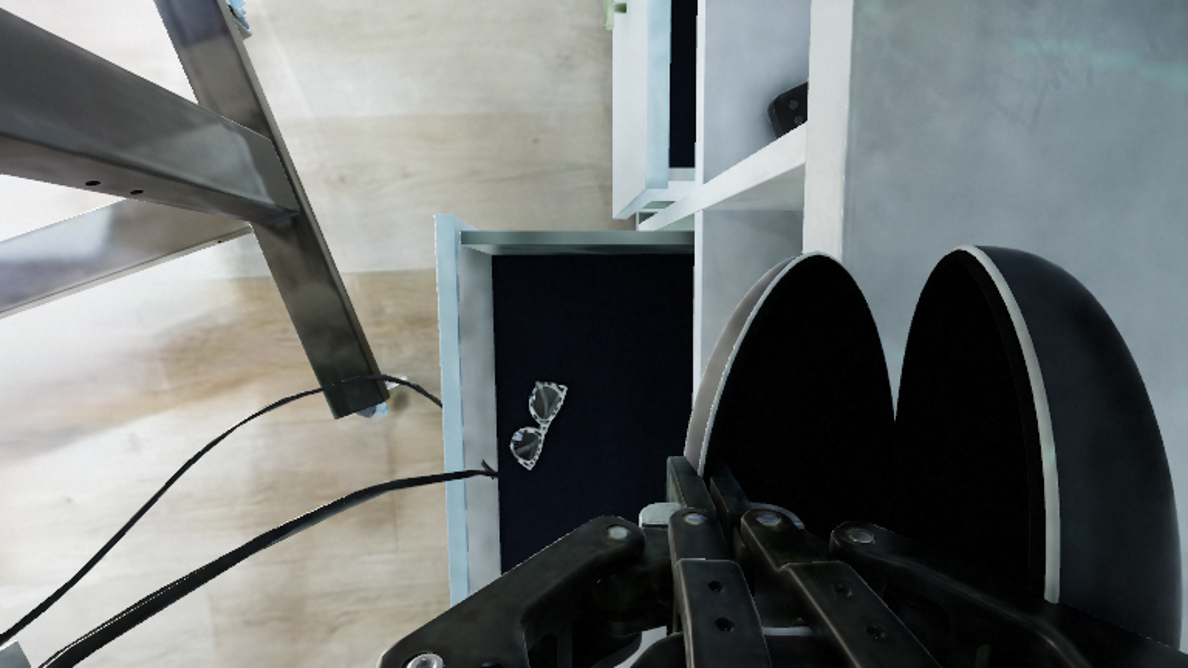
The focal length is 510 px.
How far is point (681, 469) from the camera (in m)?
0.148
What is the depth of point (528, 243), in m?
0.446
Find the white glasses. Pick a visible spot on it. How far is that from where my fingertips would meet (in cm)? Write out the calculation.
Where the fingertips would meet: at (693, 484), depth ≈ 16.1 cm
White glasses: at (525, 446), depth ≈ 67.6 cm
Forward = object depth - fingertip depth = 67.6 - 16.1 = 51.5 cm
Right of the fingertips ≈ -12.3 cm
Down from the fingertips ≈ 10.2 cm
Distance = √(forward² + right² + down²) = √(51.5² + (-12.3)² + 10.2²) = 53.9 cm
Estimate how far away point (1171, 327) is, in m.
0.226
